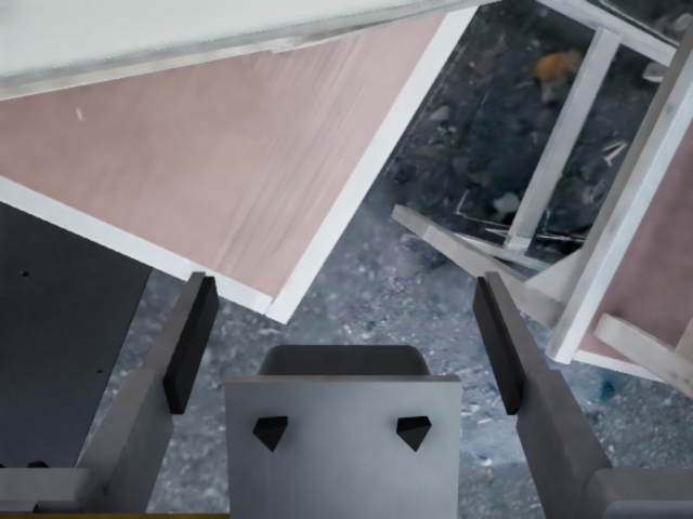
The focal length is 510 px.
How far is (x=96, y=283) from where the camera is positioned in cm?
77.2

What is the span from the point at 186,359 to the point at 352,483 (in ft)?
0.275

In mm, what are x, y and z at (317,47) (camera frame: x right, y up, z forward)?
(-24, 177, 426)

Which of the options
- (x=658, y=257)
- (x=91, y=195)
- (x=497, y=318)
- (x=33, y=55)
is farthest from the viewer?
(x=658, y=257)

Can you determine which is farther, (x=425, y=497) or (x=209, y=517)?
(x=209, y=517)

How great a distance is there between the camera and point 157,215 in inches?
17.36

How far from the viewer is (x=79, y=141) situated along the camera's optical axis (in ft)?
1.336

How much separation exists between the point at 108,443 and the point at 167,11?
8.3 cm

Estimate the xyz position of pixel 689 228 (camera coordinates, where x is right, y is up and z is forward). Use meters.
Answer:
(0.389, 0.035, 0.580)

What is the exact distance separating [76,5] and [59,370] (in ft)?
2.879

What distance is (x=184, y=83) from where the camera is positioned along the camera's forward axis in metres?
0.411

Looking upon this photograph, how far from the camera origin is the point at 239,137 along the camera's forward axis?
435 mm

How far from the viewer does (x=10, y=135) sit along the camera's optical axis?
395mm

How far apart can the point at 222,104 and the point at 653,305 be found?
0.532 m

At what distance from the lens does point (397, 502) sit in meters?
0.060

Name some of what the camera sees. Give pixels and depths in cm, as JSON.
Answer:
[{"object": "white wooden stool", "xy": [639, 347], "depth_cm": 53.5}]

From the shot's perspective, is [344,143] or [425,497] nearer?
[425,497]

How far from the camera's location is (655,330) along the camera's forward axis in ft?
2.026
